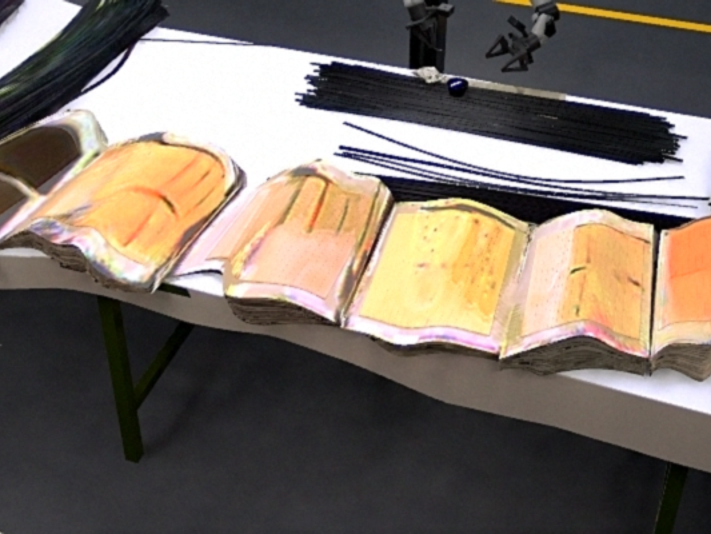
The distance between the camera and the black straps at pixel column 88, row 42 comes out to 368 centimetres.
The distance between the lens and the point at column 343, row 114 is 347 centimetres.
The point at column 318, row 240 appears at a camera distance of 286 centimetres.
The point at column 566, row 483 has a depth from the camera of 338 centimetres.
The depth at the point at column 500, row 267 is 285 centimetres.
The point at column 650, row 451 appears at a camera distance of 265 centimetres.
